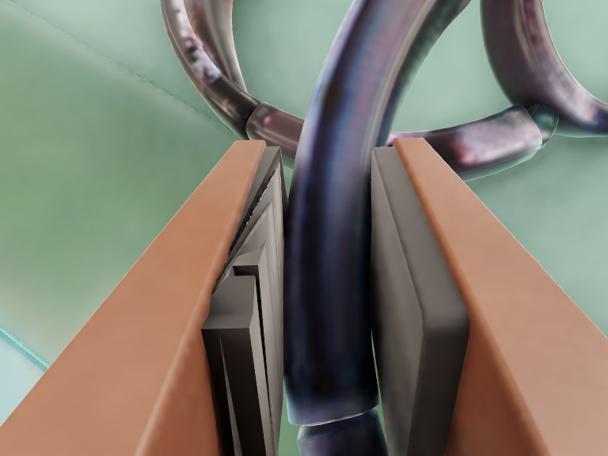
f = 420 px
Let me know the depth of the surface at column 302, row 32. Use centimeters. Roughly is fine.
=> 17 cm
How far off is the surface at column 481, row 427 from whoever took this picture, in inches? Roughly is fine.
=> 1 in
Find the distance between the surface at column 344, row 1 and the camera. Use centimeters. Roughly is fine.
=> 17 cm
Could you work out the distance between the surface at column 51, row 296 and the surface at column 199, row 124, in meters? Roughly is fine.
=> 0.08 m
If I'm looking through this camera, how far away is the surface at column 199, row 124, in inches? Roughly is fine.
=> 7 in
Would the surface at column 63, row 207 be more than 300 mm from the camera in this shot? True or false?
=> false
